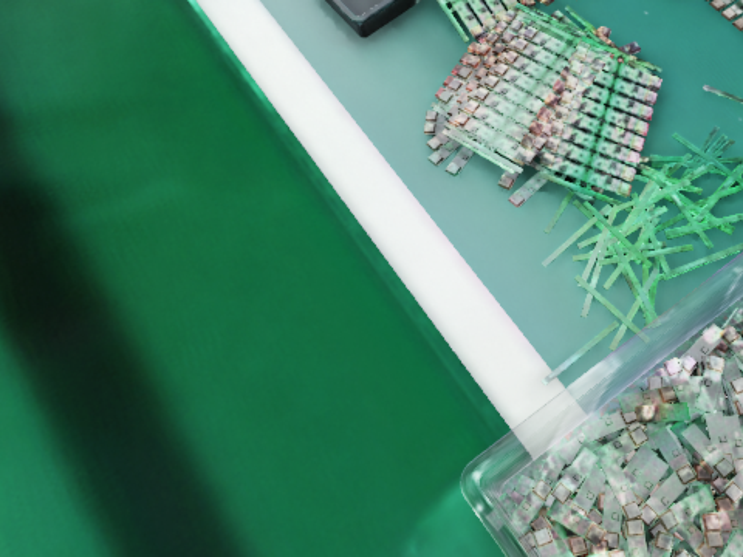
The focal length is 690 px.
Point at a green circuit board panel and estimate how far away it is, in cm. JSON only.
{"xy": [559, 146], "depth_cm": 46.8}
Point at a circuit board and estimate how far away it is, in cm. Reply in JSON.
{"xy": [627, 497], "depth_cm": 38.1}
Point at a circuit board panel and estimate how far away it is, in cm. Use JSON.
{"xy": [536, 127], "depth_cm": 46.9}
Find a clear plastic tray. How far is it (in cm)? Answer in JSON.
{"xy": [581, 398], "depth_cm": 39.5}
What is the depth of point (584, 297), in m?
0.449
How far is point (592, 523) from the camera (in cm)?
37.4
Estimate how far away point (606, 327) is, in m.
0.441
